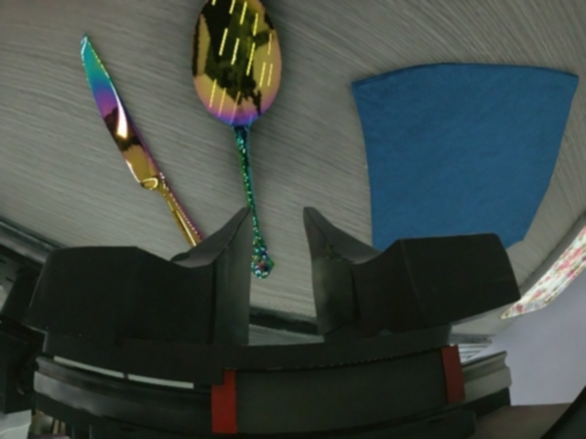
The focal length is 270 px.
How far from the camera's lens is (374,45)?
0.388 feet

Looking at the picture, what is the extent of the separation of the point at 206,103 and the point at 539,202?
0.312 m

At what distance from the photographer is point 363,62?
12.5cm

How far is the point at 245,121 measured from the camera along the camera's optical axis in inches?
5.12

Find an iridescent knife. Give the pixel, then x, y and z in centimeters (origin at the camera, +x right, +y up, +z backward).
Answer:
(143,174), at (-9.4, 2.8, -15.3)

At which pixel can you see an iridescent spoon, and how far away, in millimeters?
(250,77), 123 millimeters

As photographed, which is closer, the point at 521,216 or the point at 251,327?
the point at 521,216

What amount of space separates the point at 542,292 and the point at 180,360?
0.646 m

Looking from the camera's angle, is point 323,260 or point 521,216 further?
point 521,216

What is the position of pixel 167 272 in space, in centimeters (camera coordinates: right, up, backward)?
(-2.2, -0.9, -4.3)

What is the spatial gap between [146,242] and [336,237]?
164 millimetres

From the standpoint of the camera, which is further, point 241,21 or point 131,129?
point 131,129

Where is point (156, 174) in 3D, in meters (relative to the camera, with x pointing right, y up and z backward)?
(-0.085, 0.028, -0.154)

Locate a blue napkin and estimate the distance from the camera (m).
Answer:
[450, 167], 0.172 m

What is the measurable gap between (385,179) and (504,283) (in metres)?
0.150

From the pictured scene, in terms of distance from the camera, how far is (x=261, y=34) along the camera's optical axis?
0.107 meters

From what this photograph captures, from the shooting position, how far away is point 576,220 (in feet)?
0.805

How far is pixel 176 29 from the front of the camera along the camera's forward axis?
10.4cm

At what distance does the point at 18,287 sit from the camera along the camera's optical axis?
17.1cm

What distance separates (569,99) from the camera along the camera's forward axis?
129 mm
